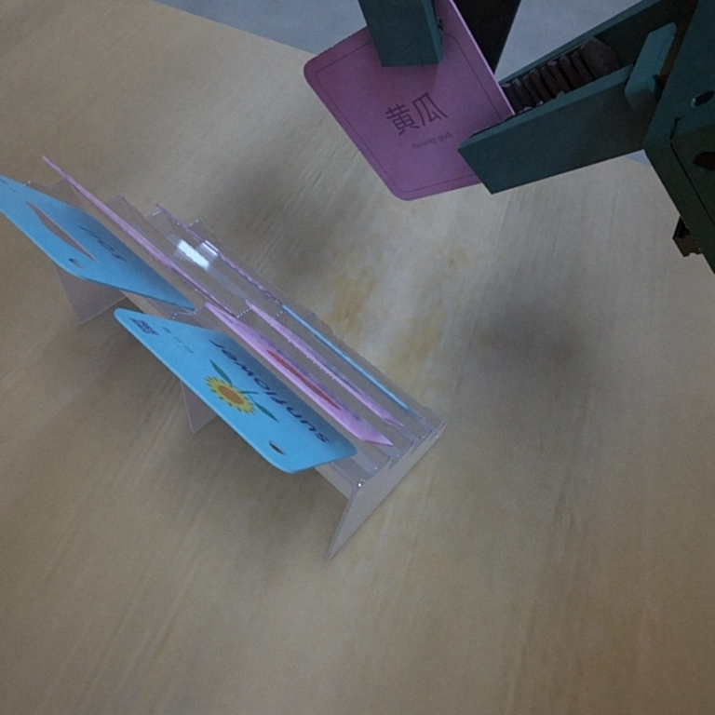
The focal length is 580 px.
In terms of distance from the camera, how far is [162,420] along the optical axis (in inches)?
12.47

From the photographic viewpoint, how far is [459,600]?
11.36 inches

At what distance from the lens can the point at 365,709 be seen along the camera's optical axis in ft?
0.844

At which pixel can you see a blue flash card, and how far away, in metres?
[51, 221], 0.227 metres

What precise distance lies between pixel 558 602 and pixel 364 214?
282mm

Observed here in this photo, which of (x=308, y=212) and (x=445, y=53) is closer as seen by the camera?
(x=445, y=53)

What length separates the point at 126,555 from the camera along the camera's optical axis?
277mm

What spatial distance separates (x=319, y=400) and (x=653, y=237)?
0.376 meters

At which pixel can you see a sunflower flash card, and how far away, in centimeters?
[198,353], 20.5 centimeters

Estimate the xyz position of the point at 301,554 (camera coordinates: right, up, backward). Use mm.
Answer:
(-28, -98, -289)

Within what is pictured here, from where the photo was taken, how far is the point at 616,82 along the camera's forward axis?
169 mm

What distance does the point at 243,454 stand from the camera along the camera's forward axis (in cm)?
31.3

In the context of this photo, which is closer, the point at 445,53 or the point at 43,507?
the point at 445,53

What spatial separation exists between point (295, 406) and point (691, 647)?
0.240 metres

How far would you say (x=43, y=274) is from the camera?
0.357 meters

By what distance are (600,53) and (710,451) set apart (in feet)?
0.865

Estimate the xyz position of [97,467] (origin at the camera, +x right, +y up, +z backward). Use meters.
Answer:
(-0.134, -0.057, -0.298)

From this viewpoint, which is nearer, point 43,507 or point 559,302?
point 43,507

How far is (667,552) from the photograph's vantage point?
12.53 inches
